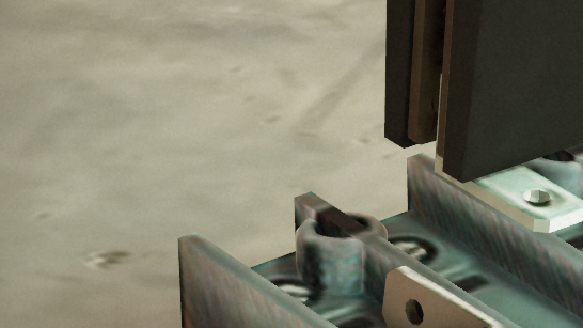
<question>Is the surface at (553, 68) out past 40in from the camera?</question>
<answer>nope</answer>
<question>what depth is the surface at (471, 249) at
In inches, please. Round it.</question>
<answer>about 21in</answer>
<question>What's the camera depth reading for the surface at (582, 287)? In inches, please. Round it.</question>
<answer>about 21in</answer>
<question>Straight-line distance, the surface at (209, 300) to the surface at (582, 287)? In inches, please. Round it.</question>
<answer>about 2in</answer>
